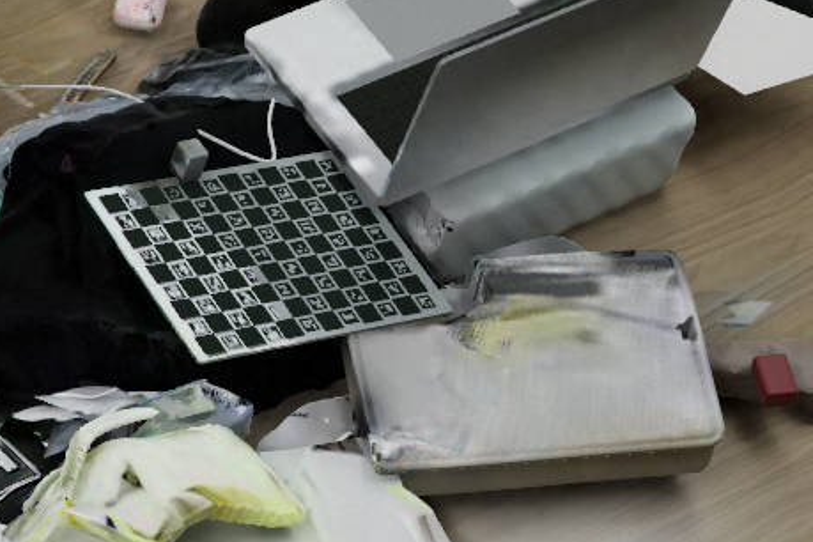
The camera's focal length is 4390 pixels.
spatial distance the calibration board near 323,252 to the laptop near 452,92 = 0.2 m
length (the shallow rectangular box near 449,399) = 0.3 m
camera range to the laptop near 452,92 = 3.7 m
